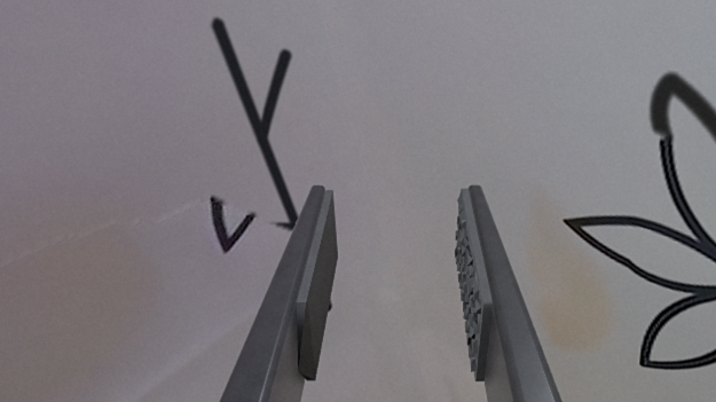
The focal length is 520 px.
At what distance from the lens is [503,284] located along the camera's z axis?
0.112m

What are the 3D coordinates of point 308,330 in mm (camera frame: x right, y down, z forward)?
(-10, 29, 116)

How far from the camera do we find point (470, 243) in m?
0.129

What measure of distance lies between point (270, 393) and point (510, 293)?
52mm

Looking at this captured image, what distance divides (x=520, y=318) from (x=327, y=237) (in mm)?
58

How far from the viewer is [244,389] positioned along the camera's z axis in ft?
0.304

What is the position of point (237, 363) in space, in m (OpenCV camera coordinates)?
(-0.021, 0.030, 0.098)

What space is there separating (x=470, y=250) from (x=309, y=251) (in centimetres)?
4.0

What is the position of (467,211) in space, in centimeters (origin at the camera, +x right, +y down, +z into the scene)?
(3.0, 0.3, 13.9)

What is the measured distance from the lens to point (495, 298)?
0.109 m

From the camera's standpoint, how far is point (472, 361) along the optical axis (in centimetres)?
12.0

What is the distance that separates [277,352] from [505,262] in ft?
0.177

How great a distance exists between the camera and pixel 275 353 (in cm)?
10.0

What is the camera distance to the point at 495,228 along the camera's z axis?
0.131 metres

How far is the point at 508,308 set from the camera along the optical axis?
0.105 m

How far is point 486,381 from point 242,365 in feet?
0.180

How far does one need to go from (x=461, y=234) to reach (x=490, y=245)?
0.022 metres

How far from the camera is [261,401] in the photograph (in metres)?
0.091
